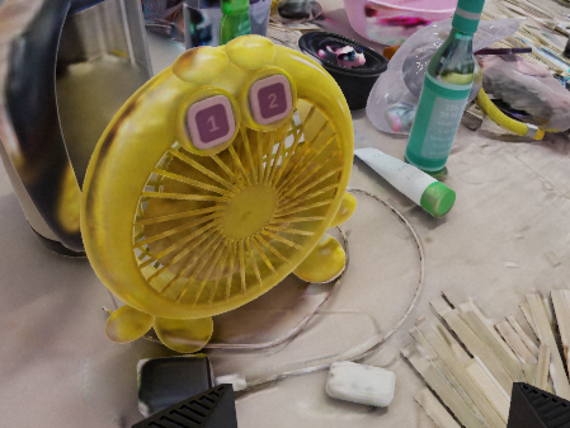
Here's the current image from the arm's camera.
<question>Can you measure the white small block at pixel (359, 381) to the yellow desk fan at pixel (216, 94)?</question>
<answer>219 mm</answer>
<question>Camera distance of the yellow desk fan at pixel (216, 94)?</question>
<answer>225 mm</answer>
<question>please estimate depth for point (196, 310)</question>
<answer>311 mm</answer>
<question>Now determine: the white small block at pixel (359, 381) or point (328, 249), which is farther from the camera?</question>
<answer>Point (328, 249)</answer>
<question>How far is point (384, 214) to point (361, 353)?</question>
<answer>163 mm</answer>
